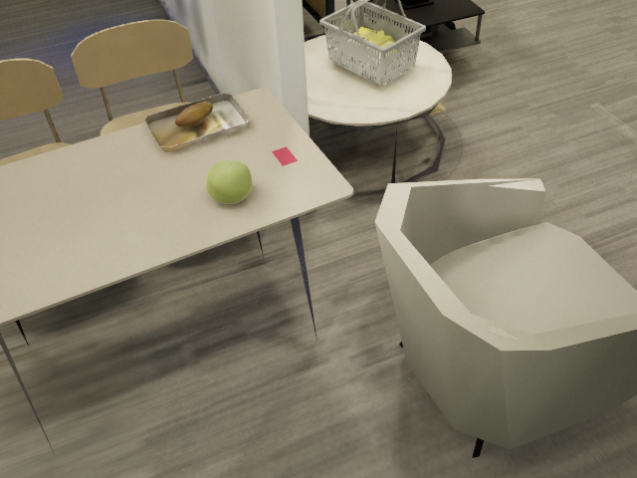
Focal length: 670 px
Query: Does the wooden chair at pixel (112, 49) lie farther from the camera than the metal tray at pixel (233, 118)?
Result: Yes.
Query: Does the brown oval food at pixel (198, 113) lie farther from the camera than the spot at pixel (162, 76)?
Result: No.
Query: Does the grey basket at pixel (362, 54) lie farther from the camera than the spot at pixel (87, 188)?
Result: Yes.
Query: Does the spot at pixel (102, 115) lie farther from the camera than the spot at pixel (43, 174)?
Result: Yes.
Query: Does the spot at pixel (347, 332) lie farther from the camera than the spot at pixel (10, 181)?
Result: Yes.
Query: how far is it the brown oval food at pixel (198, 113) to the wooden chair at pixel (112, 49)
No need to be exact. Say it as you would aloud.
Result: Sixty-four centimetres.
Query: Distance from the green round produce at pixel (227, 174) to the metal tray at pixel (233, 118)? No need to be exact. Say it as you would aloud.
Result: Forty-one centimetres.
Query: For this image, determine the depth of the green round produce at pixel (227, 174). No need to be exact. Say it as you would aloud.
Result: One hundred eighty-two centimetres.
